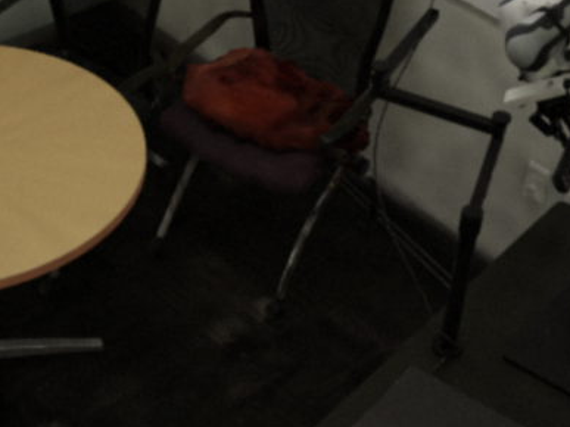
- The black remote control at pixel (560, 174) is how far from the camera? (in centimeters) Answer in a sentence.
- From where the picture was taken, the black remote control at pixel (560, 174) is about 265cm away.
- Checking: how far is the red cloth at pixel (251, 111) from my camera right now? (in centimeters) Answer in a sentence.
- The camera is separated from the red cloth at pixel (251, 111) by 353cm.
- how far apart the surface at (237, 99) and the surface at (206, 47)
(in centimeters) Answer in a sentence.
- The surface at (237, 99) and the surface at (206, 47) are 94cm apart.
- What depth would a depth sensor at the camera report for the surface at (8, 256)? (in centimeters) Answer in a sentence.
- The range from the camera to the surface at (8, 256) is 275cm.
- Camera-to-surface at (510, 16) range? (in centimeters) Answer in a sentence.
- The surface at (510, 16) appears at a camera distance of 262cm.
